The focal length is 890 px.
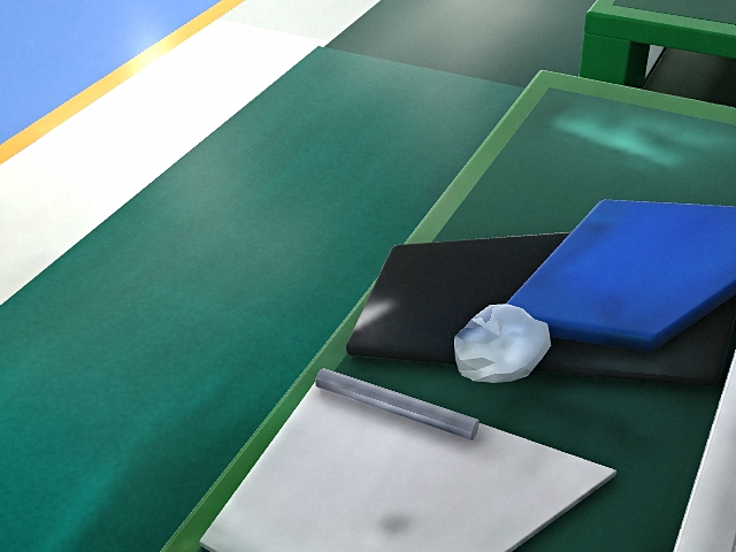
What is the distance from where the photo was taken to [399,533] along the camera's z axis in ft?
1.22

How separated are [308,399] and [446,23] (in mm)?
692

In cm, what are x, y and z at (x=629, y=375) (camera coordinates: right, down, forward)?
(12.6, 4.8, 43.0)

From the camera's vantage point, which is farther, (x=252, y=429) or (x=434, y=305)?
(x=252, y=429)

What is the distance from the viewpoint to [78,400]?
1.945 ft

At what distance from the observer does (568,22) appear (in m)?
1.00

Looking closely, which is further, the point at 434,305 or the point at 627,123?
the point at 627,123

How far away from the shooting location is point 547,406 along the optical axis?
0.43m

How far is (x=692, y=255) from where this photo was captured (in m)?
0.47

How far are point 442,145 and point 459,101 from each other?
0.08 metres

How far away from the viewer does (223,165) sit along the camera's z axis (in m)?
0.81

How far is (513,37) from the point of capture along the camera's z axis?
3.219 ft

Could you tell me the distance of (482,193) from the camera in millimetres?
562

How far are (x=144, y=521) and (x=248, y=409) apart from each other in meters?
0.10

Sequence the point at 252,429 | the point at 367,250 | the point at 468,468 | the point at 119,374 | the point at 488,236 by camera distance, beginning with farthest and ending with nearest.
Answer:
the point at 367,250
the point at 119,374
the point at 252,429
the point at 488,236
the point at 468,468

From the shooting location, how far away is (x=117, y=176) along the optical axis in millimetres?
2102

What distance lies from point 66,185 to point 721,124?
1.75 metres

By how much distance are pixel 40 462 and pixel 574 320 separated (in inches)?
13.38

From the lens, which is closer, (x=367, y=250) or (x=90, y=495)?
(x=90, y=495)

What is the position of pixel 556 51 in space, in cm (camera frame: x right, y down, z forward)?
(20.1, -24.0, 95.2)

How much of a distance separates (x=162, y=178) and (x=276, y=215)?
0.405 feet

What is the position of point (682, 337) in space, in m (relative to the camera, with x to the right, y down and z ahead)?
(0.156, 0.031, 0.443)

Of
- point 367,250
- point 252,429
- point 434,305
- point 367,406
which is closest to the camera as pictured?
point 367,406
